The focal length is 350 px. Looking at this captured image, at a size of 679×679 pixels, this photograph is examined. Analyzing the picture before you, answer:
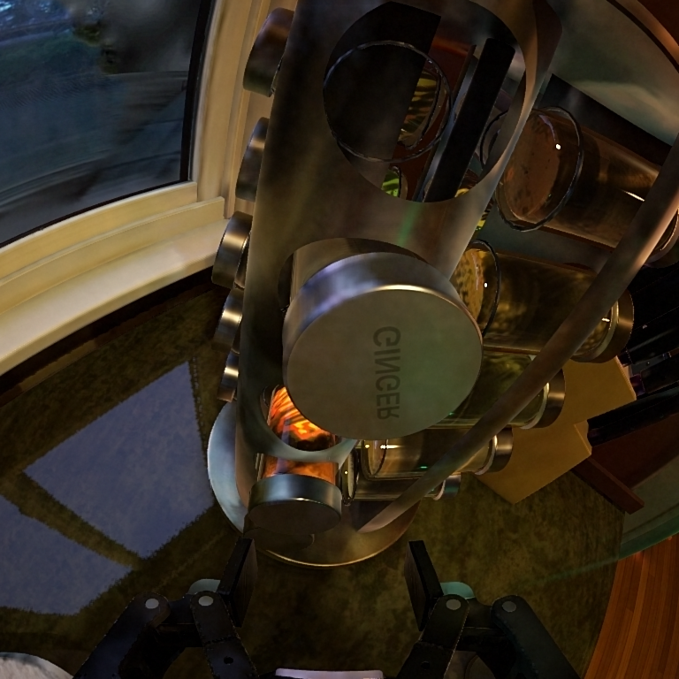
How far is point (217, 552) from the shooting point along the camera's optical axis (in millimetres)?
227

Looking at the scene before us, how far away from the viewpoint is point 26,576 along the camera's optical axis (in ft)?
0.494

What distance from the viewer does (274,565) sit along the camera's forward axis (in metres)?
0.232

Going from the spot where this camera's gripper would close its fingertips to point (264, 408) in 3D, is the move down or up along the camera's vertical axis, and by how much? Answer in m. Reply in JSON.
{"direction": "up", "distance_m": 0.044}

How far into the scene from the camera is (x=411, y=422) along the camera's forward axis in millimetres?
82

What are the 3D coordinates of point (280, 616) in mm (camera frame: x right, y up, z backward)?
(-44, -208, -203)

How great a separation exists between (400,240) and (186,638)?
14.2cm

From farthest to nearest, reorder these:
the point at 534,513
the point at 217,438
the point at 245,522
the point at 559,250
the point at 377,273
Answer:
the point at 534,513
the point at 217,438
the point at 245,522
the point at 559,250
the point at 377,273

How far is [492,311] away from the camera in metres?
0.109

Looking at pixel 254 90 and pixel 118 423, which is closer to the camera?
pixel 254 90

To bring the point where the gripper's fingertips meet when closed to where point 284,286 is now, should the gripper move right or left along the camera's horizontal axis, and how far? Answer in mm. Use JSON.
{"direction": "left", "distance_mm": 26}

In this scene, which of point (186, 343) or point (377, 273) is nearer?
point (377, 273)

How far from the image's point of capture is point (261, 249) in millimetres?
98

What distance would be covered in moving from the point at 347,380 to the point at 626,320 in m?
0.129

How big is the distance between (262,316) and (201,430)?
0.233 m

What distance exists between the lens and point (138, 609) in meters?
0.077

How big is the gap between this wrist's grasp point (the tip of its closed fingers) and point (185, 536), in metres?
0.159

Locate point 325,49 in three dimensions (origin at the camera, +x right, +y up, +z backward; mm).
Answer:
(-3, 60, -55)

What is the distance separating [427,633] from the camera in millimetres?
78

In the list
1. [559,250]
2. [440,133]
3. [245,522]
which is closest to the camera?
[440,133]

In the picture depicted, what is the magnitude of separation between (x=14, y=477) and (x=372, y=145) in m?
0.372

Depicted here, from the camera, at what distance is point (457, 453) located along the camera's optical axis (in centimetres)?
14.9

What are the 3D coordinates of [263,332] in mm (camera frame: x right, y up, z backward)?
(-25, 2, -113)

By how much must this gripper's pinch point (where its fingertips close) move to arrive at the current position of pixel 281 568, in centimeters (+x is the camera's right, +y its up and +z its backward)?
(-4.2, -8.3, -9.1)

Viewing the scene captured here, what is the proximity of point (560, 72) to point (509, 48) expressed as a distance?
0.90 inches

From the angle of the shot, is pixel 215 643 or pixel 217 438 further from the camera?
pixel 217 438

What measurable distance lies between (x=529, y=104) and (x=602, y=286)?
5.5 cm
